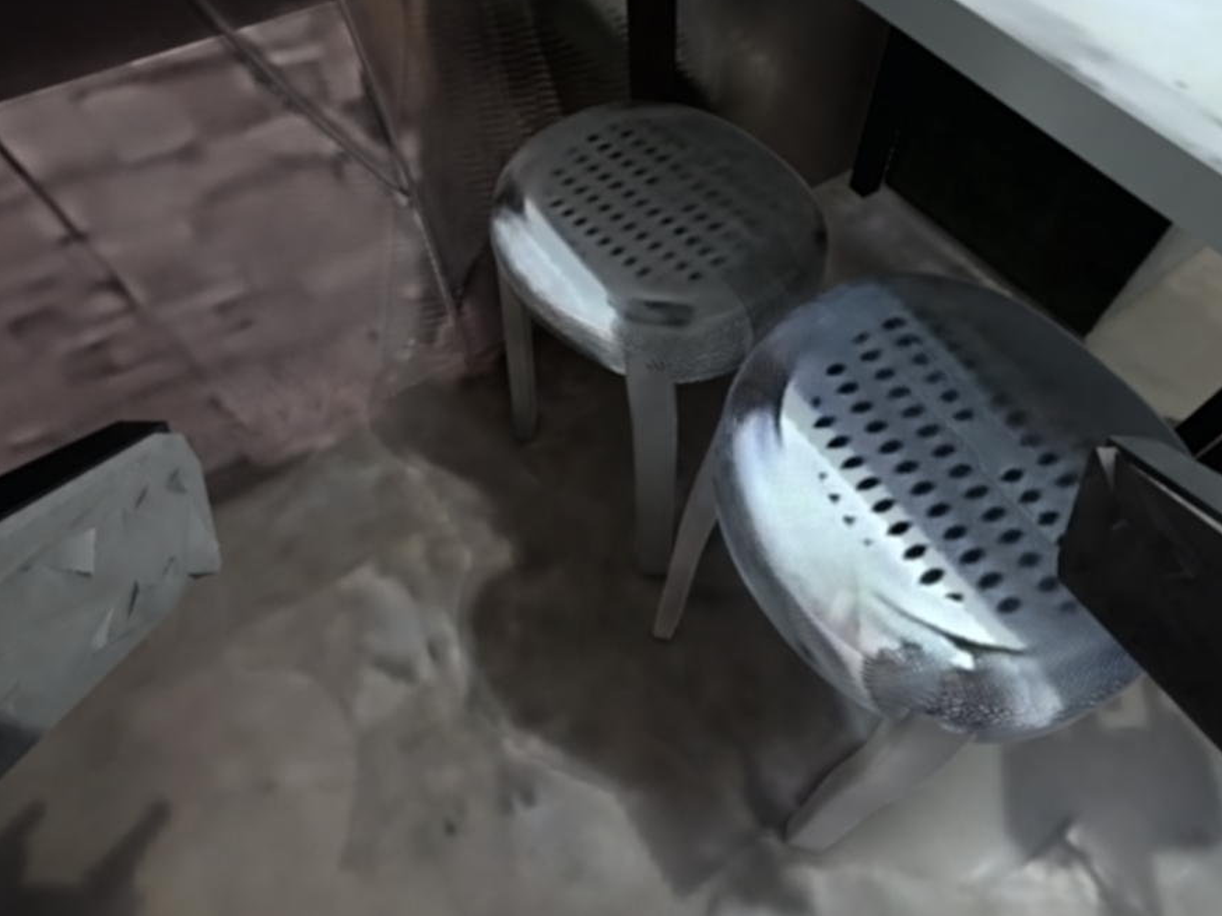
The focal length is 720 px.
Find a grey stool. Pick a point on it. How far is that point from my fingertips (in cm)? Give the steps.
Where the fingertips would meet: pixel (645, 508), depth ≈ 7.1 cm
Grey stool: pixel (594, 197), depth ≈ 66.4 cm
Forward = object depth - fingertip depth = 66.4 - 7.1 = 59.3 cm
Right of the fingertips ≈ -8.2 cm
Down from the fingertips ≈ -25.9 cm
Straight-line distance = √(forward² + right² + down²) = √(59.3² + (-8.2)² + (-25.9)²) = 65.2 cm
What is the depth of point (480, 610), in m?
0.91
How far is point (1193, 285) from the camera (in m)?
1.22
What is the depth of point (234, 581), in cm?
91.5
